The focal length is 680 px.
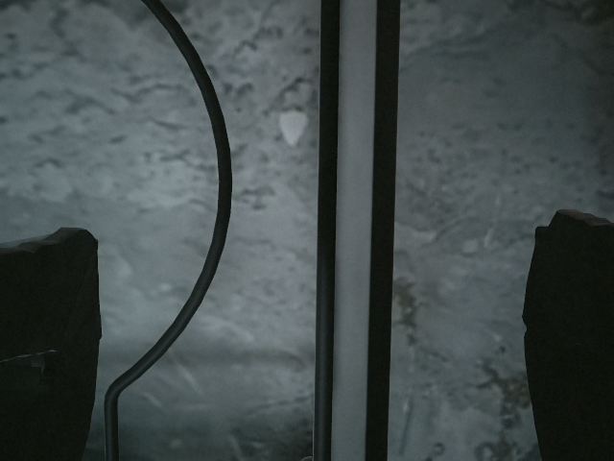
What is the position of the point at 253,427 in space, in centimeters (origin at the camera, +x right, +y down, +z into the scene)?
(-1.0, 3.7, 12.8)

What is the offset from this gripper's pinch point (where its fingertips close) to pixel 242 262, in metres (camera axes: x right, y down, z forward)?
(-0.012, 0.000, 0.050)

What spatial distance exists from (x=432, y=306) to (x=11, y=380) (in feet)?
0.262

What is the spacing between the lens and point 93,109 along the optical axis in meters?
0.121

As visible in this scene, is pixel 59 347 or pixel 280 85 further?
pixel 280 85

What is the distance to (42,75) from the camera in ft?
0.395

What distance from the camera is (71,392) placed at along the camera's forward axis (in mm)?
66

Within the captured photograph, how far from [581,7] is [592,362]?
7.8cm

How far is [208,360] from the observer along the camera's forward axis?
127 millimetres

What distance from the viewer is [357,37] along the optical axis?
6.7 cm

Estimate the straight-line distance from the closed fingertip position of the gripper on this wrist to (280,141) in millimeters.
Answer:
52

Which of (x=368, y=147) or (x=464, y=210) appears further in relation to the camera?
(x=464, y=210)

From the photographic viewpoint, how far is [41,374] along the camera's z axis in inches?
2.54

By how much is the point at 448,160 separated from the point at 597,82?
0.029m

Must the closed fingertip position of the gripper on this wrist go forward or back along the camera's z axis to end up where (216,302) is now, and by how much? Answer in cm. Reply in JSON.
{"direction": "forward", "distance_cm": 5.1}

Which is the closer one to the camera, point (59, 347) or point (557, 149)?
point (59, 347)

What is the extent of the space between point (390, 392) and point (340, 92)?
61 mm

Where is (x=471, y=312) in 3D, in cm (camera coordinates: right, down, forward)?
(3.0, 1.5, 12.5)

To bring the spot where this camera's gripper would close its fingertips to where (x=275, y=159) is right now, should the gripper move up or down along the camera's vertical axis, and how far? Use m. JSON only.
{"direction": "up", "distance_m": 0.018}

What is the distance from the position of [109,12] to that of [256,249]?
4.9cm

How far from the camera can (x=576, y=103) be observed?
121 millimetres

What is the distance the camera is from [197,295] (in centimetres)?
9.9

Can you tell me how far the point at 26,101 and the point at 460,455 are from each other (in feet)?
0.340

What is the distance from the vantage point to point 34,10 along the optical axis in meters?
0.119

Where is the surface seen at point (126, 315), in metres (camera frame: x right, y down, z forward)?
(-0.034, 0.016, 0.126)
